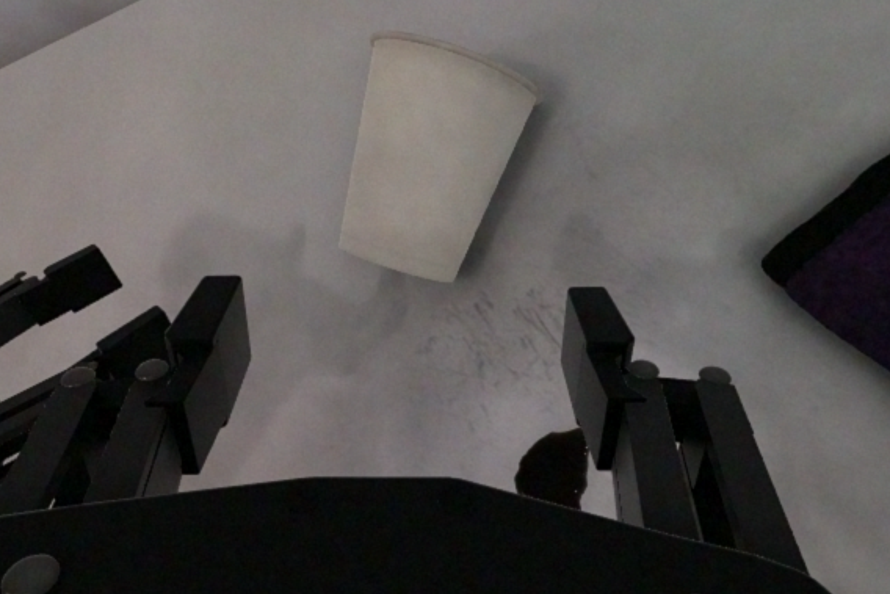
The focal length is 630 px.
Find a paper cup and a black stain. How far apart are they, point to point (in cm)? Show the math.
Paper cup: at (428, 165), depth ≈ 23.2 cm
Black stain: at (531, 464), depth ≈ 24.5 cm
Gap across the image ≈ 12.0 cm
Depth gap = 24.5 − 23.2 = 1.3 cm
Total distance = √(gap across the image² + depth gap²) = √(12.0² + 1.3²) = 12.1 cm
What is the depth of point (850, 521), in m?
0.193
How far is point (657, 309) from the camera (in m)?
0.234
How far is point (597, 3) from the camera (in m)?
0.271
